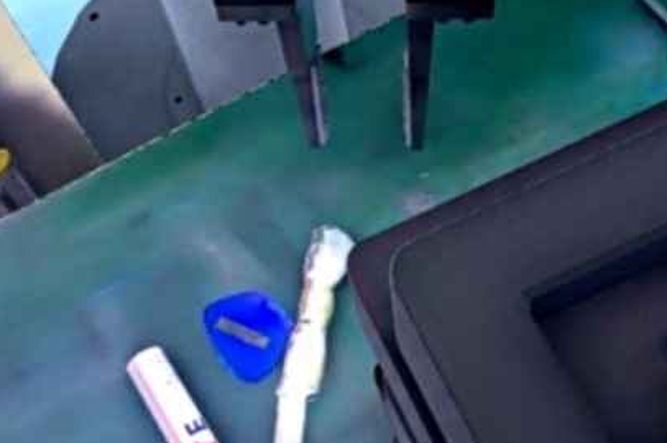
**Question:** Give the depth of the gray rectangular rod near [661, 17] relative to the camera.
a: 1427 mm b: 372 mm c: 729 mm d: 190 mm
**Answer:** b

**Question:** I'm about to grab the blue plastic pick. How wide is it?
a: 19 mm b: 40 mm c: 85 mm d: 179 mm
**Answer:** b

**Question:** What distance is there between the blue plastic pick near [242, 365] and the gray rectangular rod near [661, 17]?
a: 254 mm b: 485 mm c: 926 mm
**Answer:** a

